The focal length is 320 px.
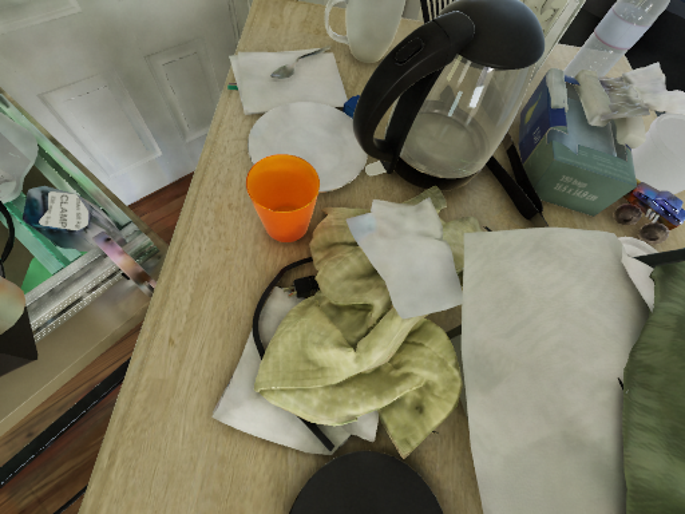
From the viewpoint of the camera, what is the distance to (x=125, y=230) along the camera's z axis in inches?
16.64

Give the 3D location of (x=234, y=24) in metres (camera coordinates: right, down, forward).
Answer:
(-0.396, -0.853, 1.166)

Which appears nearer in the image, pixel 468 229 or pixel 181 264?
pixel 181 264

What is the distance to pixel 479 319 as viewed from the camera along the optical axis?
0.684 feet

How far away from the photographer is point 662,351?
15.6 cm

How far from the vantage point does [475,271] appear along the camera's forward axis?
8.56 inches

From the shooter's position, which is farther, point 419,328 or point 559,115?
point 559,115

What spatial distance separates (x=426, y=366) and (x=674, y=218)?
0.442 metres

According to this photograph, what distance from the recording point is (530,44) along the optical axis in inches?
12.18

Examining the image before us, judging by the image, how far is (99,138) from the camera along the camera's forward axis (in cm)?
113.8

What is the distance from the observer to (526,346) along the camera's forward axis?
18.6cm

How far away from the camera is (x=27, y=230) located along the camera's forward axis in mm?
408

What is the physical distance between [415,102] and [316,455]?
390 mm

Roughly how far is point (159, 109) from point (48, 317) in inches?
43.39

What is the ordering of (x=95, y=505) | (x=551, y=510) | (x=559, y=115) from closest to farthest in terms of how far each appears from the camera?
(x=551, y=510) → (x=95, y=505) → (x=559, y=115)

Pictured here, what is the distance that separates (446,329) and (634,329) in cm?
21.7

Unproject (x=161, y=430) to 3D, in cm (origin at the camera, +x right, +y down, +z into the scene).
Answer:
(-17.3, 16.5, 30.3)
